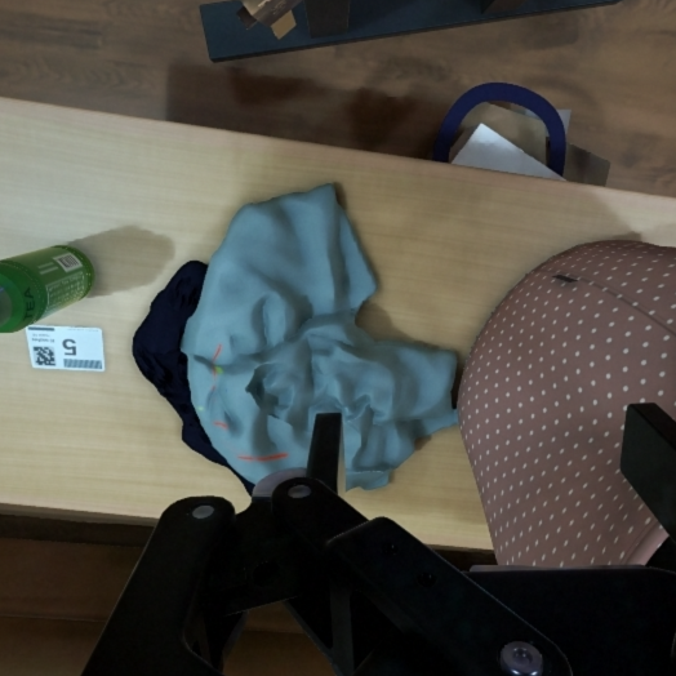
Where along the depth axis is the green bottle at 16,307, counting from the camera (m)? Leave out the unit.
0.536
Where along the depth axis is the card at 57,351, counting from the camera (m)? Leave out the unit.
0.720
Where along the depth axis is the light blue shirt at 293,266, counting from the camera (m)? Leave out the unit.
0.659
Where along the depth axis is point 377,288, counting from the camera (m)? Leave out the unit.
0.694
Where along the depth axis is point 308,133, counting from the camera (m)? Leave out the unit.
1.082
Where along the depth axis is point 324,18, counting from the camera (m)? Leave out the unit.
0.849
Does point 35,645 fall at a range of less than 2 m from the camera? True or false?
True
From the viewpoint of this shot, is point 45,627 under 2 m away? True or false?
True
